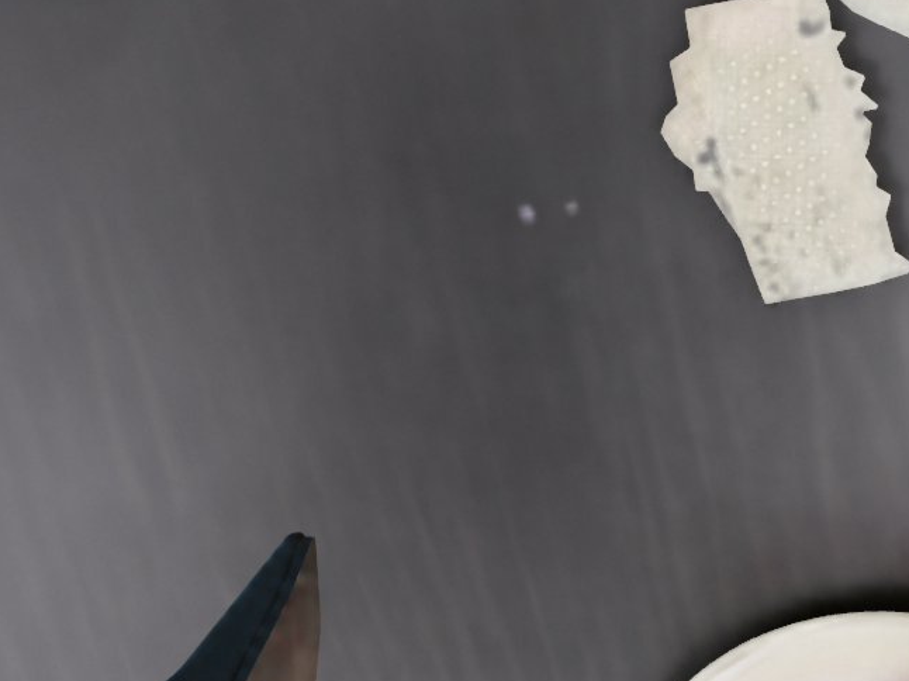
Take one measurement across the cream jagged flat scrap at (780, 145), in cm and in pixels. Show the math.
True span ≈ 2.9 cm
Edge pixels: (686, 165), (870, 127)
Span in pixels = √((870 - 686)² + (165 - 127)²) = 188 px
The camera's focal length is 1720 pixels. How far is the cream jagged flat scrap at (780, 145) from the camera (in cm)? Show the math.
Distance = focal length × true span / span in pixels = 1720 × 2.9 / 188 = 26.5 cm
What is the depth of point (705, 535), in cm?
29.2
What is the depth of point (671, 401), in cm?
28.6
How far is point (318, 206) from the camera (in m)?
0.29
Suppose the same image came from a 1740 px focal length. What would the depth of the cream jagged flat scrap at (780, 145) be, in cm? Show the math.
Distance = focal length × true span / span in pixels = 1740 × 2.9 / 188 = 26.8 cm
